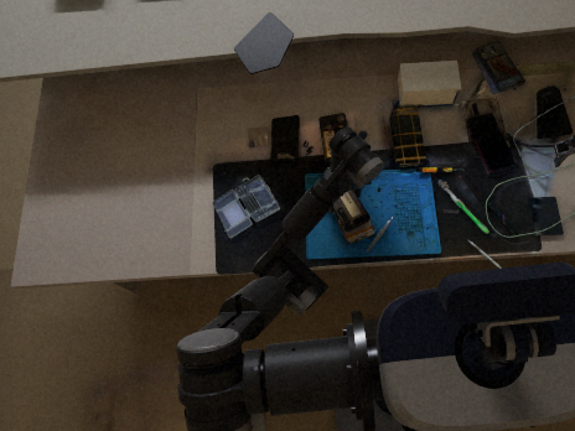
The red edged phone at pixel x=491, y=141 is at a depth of 1.35 meters.
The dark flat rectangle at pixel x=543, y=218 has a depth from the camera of 1.27 meters.
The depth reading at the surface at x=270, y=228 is 1.35 meters.
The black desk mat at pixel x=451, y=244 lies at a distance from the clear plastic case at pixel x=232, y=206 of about 0.57 meters.
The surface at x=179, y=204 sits 1.41 meters from the camera.
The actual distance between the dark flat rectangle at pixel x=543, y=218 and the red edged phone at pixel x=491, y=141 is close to 0.24 meters.
